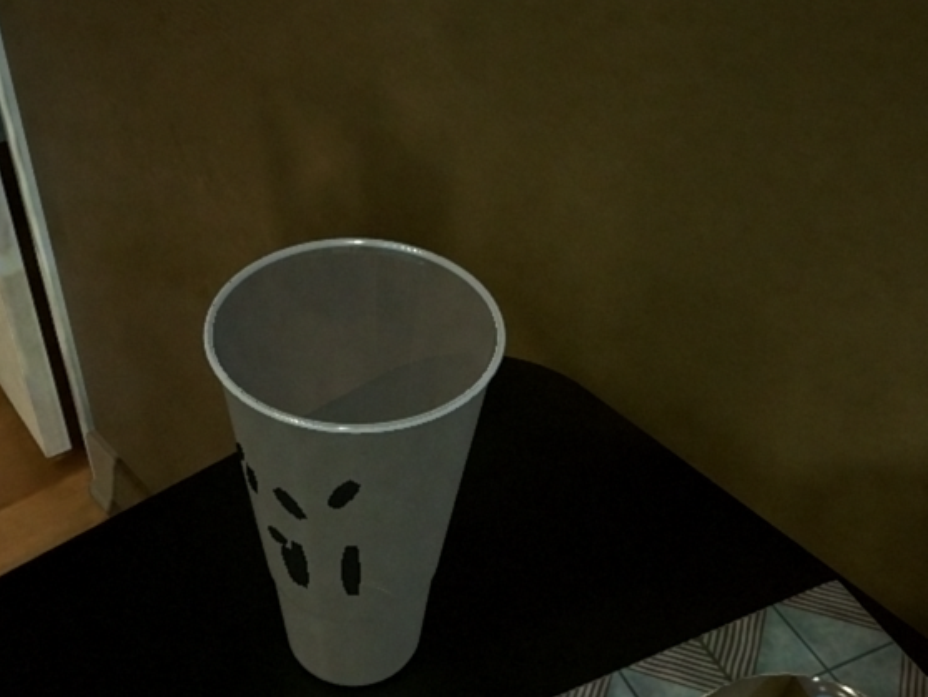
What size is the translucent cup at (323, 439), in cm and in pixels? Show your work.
Physical size: about 14.0 cm
Opposite edges: (278, 595), (383, 239)
Size in the image = sqrt((383 - 278)^2 + (595 - 239)^2) = 371 px
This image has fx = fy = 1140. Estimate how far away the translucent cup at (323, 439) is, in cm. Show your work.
Distance from the camera = focal length * physical size / size in the image = 1140 * 14.0 / 371 = 43.0 cm
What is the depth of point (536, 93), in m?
0.54
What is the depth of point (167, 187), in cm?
92.7
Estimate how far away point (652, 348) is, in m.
0.56
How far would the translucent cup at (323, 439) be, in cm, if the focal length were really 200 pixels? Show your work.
Distance from the camera = focal length * physical size / size in the image = 200 * 14.0 / 371 = 7.5 cm
